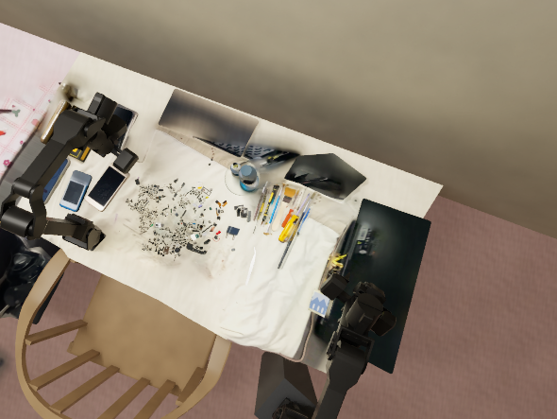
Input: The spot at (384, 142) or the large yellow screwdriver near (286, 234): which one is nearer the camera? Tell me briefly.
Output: I'd say the large yellow screwdriver near (286, 234).
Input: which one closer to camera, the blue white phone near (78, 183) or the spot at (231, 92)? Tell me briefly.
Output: The blue white phone near (78, 183) is closest.
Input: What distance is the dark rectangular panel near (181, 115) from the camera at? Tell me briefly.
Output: 1.31 meters from the camera.
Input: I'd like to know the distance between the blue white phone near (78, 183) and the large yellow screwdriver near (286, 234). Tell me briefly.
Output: Around 0.67 meters, point to point.
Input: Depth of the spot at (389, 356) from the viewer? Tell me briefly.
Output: Depth: 1.24 meters.
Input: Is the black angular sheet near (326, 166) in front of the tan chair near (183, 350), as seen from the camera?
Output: yes
